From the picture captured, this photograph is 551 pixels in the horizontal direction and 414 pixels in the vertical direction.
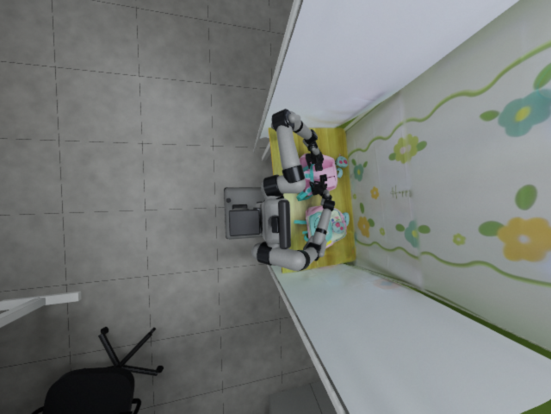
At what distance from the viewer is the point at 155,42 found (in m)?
1.986

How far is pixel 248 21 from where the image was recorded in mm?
2114

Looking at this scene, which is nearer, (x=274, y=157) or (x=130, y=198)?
(x=274, y=157)

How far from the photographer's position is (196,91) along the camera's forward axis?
204.3cm

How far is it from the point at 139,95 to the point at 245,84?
955 mm

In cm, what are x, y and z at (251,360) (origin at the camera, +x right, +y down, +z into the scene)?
(-21.0, 157.1, 214.2)

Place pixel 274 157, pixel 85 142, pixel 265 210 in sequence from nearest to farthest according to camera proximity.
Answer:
pixel 265 210 → pixel 274 157 → pixel 85 142

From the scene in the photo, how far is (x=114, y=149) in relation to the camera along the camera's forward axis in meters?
1.941

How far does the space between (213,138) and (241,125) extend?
1.012 ft

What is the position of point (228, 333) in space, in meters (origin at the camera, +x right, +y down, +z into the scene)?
(-0.434, 1.260, 2.104)

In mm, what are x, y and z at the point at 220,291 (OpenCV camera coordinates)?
(-506, 831, 2090)

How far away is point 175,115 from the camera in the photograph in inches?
79.34

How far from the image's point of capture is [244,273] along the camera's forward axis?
2.124 m

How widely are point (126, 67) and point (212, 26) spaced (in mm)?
877

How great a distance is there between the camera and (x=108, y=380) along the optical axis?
1510mm

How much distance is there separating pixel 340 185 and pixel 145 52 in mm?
2108

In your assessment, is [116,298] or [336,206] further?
[116,298]

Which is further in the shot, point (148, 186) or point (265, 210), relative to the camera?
point (148, 186)

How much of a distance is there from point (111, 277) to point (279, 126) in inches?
80.31

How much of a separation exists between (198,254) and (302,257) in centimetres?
149.5

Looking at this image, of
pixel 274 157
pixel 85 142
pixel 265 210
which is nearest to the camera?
pixel 265 210

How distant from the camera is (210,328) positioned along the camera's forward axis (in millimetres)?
2077

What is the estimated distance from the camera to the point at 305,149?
145.0 centimetres
